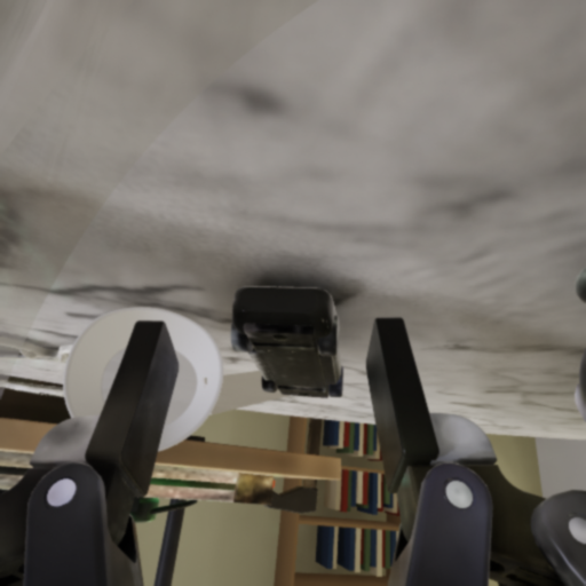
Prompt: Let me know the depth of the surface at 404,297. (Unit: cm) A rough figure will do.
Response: 11 cm.

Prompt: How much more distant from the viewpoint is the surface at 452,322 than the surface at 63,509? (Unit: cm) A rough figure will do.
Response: 6 cm.

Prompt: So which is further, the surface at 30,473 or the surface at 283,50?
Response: The surface at 30,473.

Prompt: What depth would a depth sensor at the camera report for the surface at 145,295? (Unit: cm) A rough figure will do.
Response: 13 cm.

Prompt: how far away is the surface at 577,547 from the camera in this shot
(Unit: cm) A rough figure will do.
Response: 6 cm.

